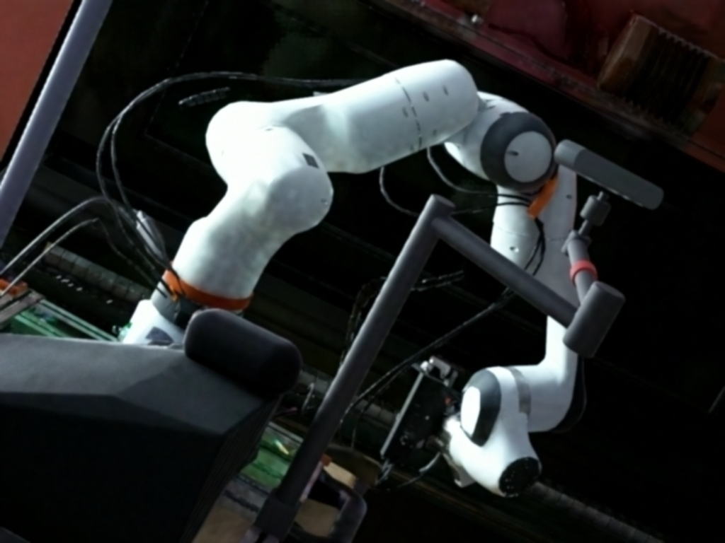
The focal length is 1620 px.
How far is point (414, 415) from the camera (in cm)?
241.6
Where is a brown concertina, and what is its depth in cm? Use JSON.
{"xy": [668, 63], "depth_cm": 292.3}
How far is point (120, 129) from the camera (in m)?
2.789
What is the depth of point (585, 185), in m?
2.810
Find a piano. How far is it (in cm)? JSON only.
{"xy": [523, 66], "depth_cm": 276.3}
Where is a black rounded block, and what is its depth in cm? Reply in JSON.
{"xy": [278, 365], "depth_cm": 182.9}
